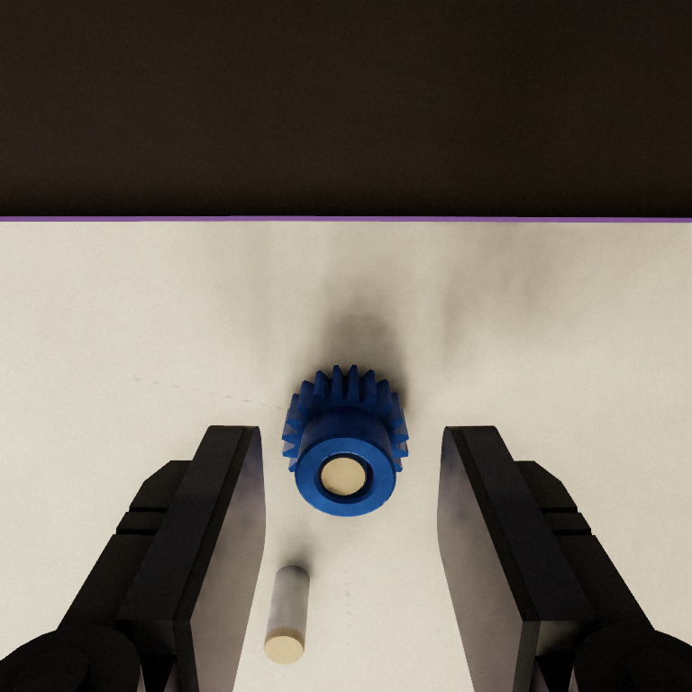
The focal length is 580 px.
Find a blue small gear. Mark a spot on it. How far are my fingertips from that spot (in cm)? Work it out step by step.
Where the fingertips would meet: at (351, 505), depth ≈ 8.2 cm
Blue small gear: at (364, 432), depth ≈ 8.9 cm
Ahead = object depth − fingertip depth = 8.9 − 8.2 = 0.7 cm
Right of the fingertips ≈ 0.2 cm
Down from the fingertips ≈ -0.9 cm
Straight-line distance = √(ahead² + right² + down²) = √(0.7² + 0.2² + (-0.9)²) = 1.2 cm
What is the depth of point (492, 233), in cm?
9.7
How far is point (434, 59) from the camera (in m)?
0.094
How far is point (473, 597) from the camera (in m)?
0.067
